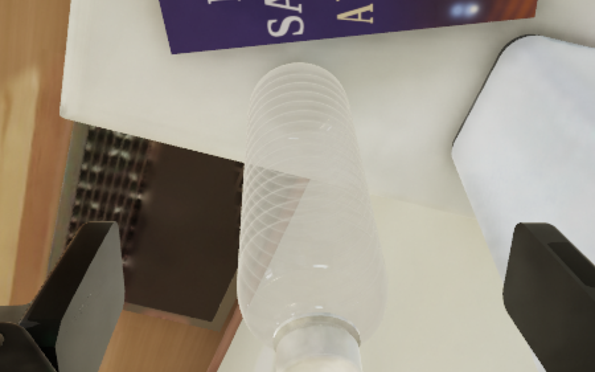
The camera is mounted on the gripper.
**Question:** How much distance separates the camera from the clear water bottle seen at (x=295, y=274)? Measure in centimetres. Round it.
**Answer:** 20

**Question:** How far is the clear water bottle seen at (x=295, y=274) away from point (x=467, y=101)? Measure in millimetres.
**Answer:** 202

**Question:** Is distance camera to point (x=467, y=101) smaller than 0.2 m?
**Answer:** No.

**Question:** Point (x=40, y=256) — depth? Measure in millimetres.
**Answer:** 1303

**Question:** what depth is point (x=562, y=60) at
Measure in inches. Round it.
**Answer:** 12

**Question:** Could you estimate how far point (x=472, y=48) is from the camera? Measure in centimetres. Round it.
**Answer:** 33

